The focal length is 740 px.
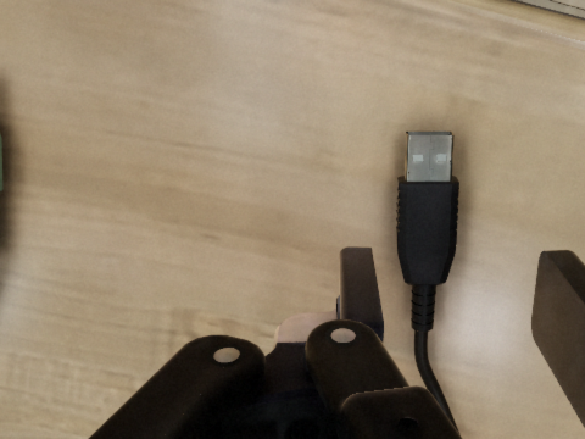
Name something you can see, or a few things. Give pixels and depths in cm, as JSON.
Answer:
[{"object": "black usb plug", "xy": [439, 217], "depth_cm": 19.5}]

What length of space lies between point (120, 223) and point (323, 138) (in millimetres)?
62

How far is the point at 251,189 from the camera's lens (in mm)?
204

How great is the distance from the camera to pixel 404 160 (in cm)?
19.9

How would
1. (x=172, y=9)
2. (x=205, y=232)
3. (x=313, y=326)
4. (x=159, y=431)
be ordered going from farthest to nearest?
1. (x=205, y=232)
2. (x=172, y=9)
3. (x=313, y=326)
4. (x=159, y=431)

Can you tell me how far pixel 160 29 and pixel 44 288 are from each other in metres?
0.084

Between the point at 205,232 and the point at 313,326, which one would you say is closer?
the point at 313,326

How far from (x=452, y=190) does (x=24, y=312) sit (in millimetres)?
130

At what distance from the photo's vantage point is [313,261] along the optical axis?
0.211 metres

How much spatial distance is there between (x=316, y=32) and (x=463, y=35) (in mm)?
37

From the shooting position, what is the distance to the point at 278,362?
4.77 inches

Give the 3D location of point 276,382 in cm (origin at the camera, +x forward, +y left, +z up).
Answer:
(11.6, 0.3, -2.5)

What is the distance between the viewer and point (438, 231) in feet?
0.645

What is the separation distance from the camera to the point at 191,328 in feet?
0.724

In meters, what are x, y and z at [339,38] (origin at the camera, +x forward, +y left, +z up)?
(0.189, -0.012, 0.046)

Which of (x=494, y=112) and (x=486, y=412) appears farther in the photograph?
(x=486, y=412)

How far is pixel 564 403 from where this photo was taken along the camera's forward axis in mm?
222

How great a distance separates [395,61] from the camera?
190mm
